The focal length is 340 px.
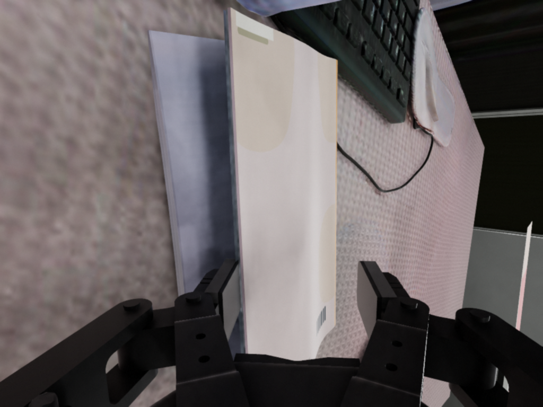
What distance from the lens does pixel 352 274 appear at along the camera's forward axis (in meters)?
0.329

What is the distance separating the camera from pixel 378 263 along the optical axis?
0.377m

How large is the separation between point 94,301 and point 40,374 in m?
0.069

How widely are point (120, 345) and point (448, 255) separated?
650 millimetres

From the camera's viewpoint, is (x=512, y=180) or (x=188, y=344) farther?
(x=512, y=180)

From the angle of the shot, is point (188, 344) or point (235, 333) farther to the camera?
point (235, 333)

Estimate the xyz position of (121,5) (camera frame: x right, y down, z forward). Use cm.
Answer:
(-6.1, -8.1, 14.0)

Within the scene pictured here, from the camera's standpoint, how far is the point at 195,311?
10.5cm

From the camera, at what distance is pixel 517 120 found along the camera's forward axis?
109.2cm

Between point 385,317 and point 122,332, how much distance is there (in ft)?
0.246

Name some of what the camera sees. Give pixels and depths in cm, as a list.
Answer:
- notebook (259, 184): 15.7 cm
- white slipper (430, 93): 40.5 cm
- keyboard cable (339, 147): 27.9 cm

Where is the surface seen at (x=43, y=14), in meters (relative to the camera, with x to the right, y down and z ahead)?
(-0.080, -0.066, 0.120)

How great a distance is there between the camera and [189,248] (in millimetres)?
169

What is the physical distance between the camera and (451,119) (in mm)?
534

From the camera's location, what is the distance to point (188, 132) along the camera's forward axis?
0.536ft

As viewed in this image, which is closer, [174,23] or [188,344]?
[188,344]

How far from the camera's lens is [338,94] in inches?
10.88

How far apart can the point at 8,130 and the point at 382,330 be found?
13.3 cm
